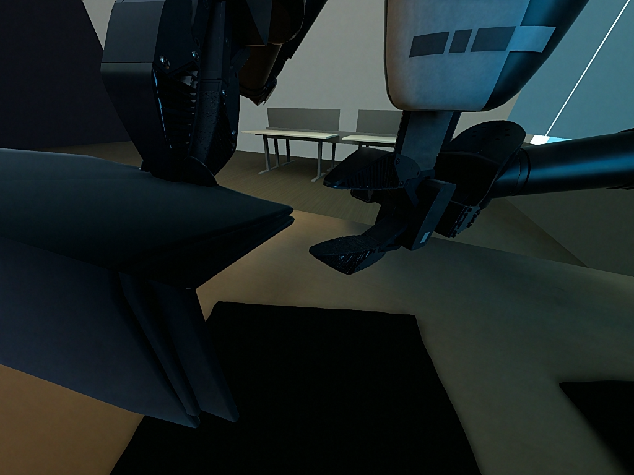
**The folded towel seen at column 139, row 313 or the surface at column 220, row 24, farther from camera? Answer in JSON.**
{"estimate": "surface at column 220, row 24"}

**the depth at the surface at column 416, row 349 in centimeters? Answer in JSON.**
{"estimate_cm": 24.4}

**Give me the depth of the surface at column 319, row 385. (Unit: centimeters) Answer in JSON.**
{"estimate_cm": 20.8}

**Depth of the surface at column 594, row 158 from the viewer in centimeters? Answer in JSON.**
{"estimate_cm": 24.7}

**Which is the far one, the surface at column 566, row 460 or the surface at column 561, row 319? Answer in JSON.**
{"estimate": "surface at column 561, row 319"}

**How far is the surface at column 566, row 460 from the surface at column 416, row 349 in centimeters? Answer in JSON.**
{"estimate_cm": 13.4}

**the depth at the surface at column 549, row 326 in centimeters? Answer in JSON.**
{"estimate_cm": 28.2}

